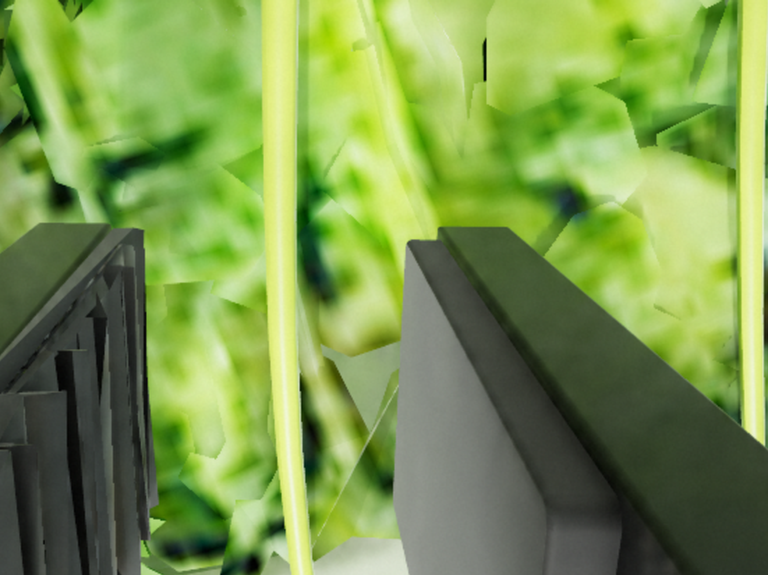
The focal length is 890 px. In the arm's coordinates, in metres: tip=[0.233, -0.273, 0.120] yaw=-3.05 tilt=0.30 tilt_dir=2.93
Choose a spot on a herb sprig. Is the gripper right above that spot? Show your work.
Herb sprig: at (749, 50)
Spot straight below the gripper: (208, 266)
Gap right in the picture ≈ 0.054 m
Gap up in the picture ≈ 0.028 m
Picture right, in the arm's axes = (cos(yaw), sin(yaw)) = (cos(-3.05), sin(-3.05)) = (-0.996, -0.091)
Picture up, in the arm's axes = (-sin(yaw), cos(yaw)) = (0.091, -0.996)
Move = gap right × picture right + gap up × picture up = 0.054 × (-0.996, -0.091) + 0.028 × (0.091, -0.996) = (-0.051, -0.033) m
Goal = tip + move = (0.233, -0.273) + (-0.051, -0.033) = (0.182, -0.306) m
Distance to move = √((-0.051)² + (-0.033)²) = 0.061 m
Lined up (within 0.02 m)? 0.061 ≥ 0.02, so no
